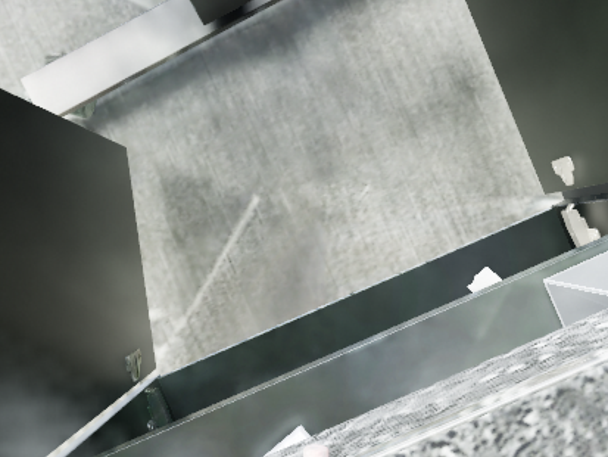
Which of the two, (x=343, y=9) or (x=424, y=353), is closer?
(x=424, y=353)

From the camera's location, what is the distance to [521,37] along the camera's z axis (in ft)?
2.579

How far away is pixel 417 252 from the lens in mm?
1026

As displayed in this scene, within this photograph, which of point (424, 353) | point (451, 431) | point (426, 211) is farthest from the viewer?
point (426, 211)

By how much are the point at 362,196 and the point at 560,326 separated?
52.0 cm

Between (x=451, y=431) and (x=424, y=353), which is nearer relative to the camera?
(x=451, y=431)

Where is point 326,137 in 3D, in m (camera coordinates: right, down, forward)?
(0.034, -0.137, 1.032)

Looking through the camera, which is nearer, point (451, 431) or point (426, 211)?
point (451, 431)

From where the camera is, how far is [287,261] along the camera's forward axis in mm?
1031

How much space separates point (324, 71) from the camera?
1.033 meters

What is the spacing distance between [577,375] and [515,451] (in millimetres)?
24

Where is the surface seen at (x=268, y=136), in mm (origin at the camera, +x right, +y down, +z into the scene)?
(-53, -140, 1034)

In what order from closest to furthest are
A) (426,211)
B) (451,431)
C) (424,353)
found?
(451,431)
(424,353)
(426,211)

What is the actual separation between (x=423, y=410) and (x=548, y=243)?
2.527 ft

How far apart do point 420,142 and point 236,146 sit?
0.918ft

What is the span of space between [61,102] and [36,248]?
420 mm

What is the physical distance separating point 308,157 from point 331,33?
191mm

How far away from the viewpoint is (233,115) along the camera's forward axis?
1.036 meters

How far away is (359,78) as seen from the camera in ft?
3.385

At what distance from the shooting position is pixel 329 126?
1.032 m

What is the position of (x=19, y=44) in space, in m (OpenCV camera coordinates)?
(-0.431, -0.278, 1.046)

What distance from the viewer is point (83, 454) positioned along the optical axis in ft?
1.996

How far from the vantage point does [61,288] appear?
63.9cm
